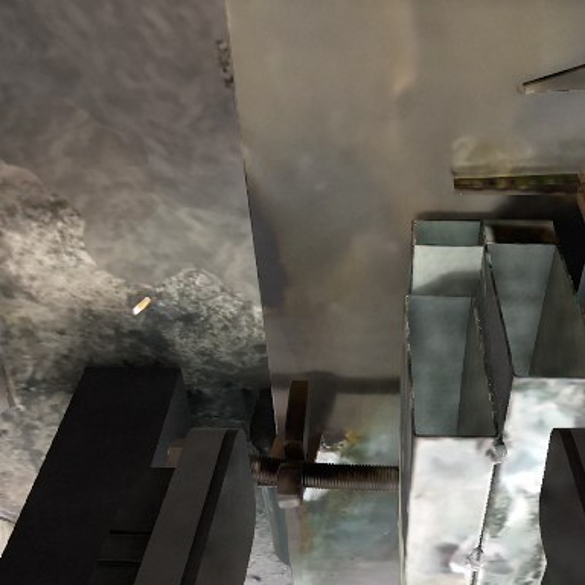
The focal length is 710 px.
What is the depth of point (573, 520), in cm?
9.0
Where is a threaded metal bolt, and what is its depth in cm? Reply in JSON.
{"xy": [334, 473], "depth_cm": 41.1}
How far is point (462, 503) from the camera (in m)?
0.338
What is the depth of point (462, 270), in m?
0.368
